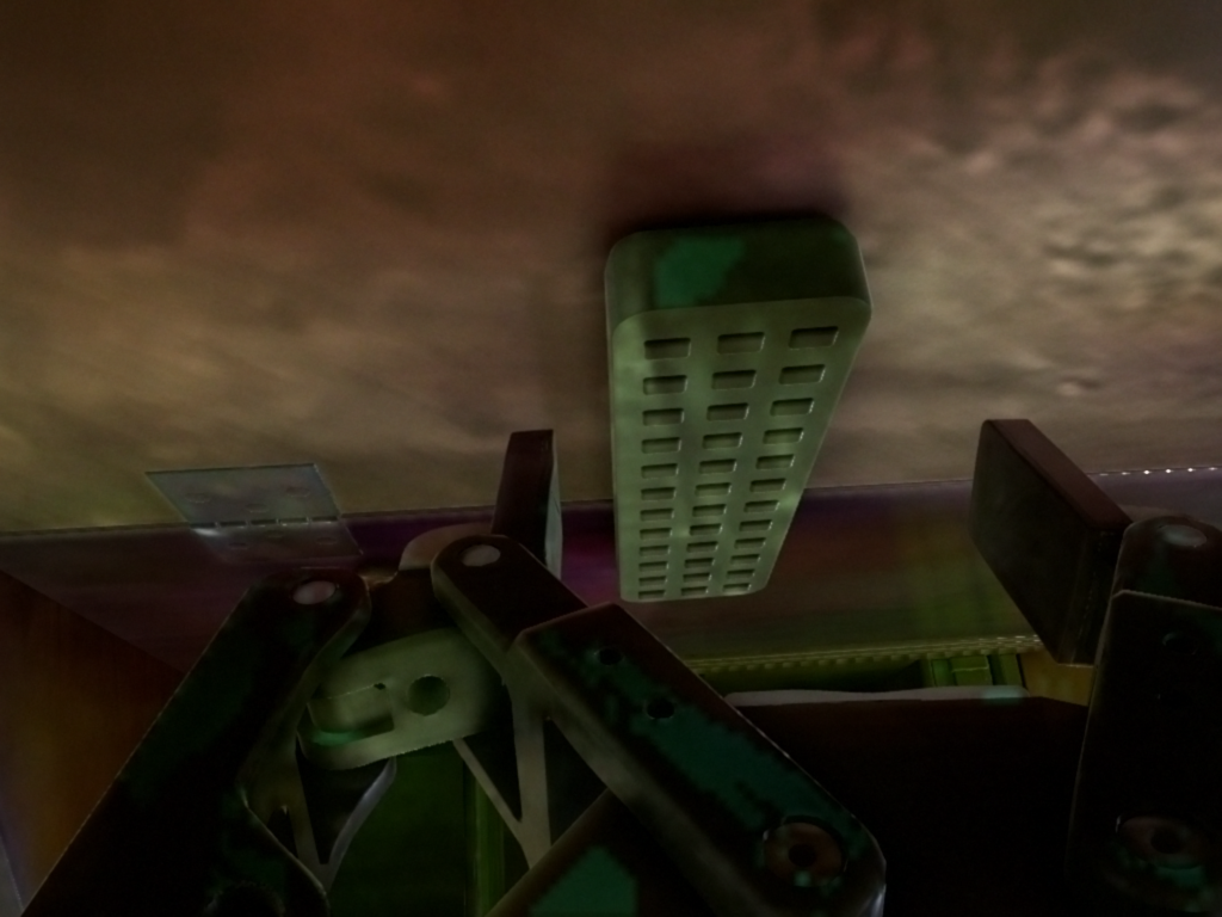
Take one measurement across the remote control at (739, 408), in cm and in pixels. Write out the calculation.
Real size ≈ 4.6 cm
Edges: (610, 414), (836, 405)
Size in pixels = √((836 − 610)² + (414 − 405)²) = 226 px
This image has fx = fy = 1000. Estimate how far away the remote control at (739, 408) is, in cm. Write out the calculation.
Distance from the camera = focal length × real size ÷ size in pixels = 1000 × 4.6 ÷ 226 = 20.4 cm
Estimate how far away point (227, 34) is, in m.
0.134
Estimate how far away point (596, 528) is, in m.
0.310
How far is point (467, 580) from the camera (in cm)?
11.2
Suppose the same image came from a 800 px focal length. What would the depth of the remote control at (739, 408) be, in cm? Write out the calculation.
Distance from the camera = focal length × real size ÷ size in pixels = 800 × 4.6 ÷ 226 = 16.3 cm
